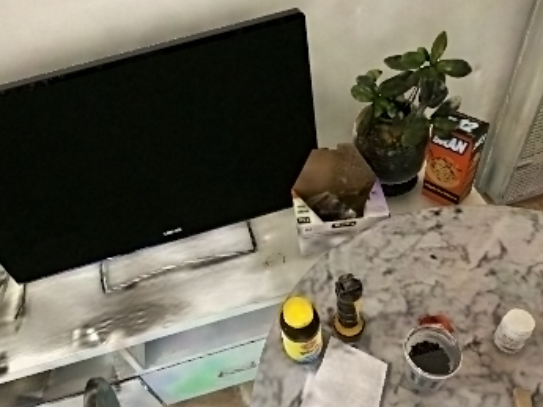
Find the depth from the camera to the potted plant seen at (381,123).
Maybe 120.0 cm.
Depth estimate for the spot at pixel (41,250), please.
122.3 cm from the camera.
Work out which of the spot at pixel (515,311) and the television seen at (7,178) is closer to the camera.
Going with the spot at pixel (515,311).
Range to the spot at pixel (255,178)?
The spot at pixel (255,178) sits about 124.7 cm away.
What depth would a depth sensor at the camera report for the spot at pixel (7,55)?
Somewhere near 105.5 cm.
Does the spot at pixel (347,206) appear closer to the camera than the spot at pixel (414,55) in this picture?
no
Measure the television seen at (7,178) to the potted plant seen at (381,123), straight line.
Straight line: 96.6 cm.
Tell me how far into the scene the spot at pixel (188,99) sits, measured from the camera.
Its depth is about 103.5 cm.
